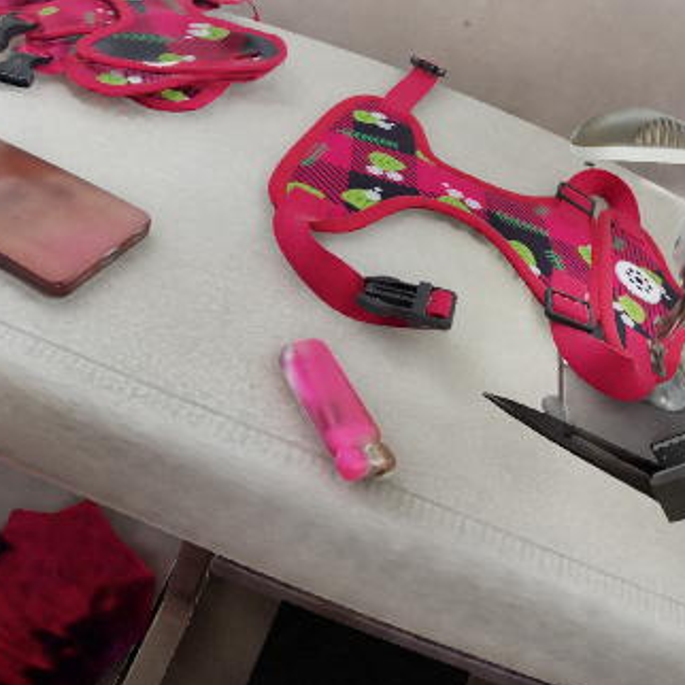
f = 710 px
Tell me if the red patterned dog harness at column 343, row 169 is farther away than the pink plastic lighter at column 356, row 445. (Y/N)
Y
Figure out whether the phone at column 32, row 239 or the point at column 628, row 415 is nearer the camera.
the phone at column 32, row 239
30 cm — is the point at column 77, row 3 closer than that to the camera? (Y/N)
N
Estimate how far from the lens the point at column 39, row 56 is.
around 45.7 cm
